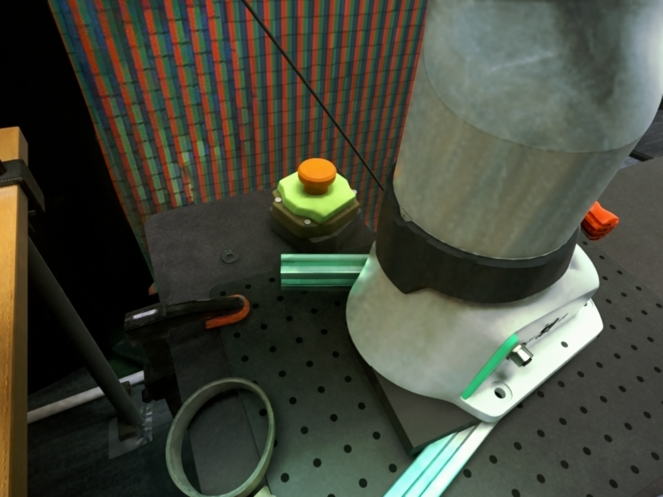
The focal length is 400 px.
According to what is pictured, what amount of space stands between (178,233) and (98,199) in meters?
0.55

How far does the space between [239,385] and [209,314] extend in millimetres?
73

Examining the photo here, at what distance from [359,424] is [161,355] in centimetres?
19.9

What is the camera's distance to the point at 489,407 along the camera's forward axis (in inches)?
11.44

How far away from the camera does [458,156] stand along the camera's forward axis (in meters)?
0.18

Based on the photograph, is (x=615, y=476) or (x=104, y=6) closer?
(x=615, y=476)

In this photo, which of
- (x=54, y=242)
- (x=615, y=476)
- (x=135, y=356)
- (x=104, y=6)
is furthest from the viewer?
(x=135, y=356)

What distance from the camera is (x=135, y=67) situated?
2.656 ft

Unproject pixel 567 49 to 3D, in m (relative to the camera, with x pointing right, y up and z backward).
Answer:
(0.092, 0.077, -0.157)

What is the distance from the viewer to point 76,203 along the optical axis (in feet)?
2.85

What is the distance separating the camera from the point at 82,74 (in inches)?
30.50

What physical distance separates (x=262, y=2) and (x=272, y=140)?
1.049 ft

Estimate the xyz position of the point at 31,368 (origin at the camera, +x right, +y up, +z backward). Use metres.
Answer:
(-0.769, -0.309, -1.033)

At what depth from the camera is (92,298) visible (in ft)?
3.44

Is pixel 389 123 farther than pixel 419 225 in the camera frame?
Yes

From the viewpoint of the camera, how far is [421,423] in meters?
0.29

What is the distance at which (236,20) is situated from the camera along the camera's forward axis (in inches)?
32.93
